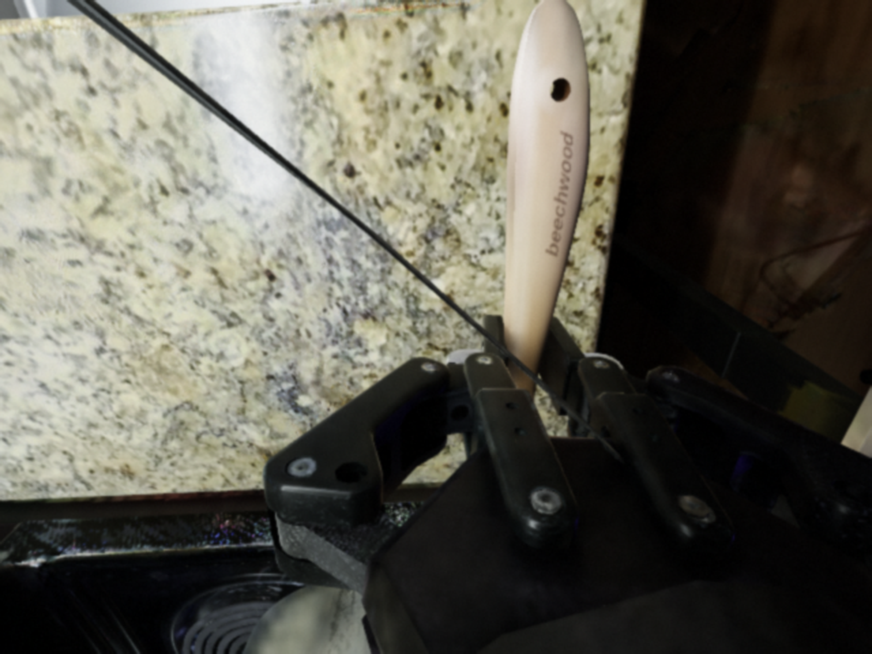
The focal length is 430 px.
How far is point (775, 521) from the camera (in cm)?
7.8
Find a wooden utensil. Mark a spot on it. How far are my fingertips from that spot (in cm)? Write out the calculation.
Where the fingertips would meet: pixel (518, 338), depth ≈ 17.1 cm
Wooden utensil: pixel (545, 123), depth ≈ 11.9 cm
Ahead = object depth - fingertip depth = 11.9 - 17.1 = -5.2 cm
Right of the fingertips ≈ -0.2 cm
Down from the fingertips ≈ -6.1 cm
Straight-line distance = √(ahead² + right² + down²) = √((-5.2)² + (-0.2)² + (-6.1)²) = 8.0 cm
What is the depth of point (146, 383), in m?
0.37
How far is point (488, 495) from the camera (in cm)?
8.2
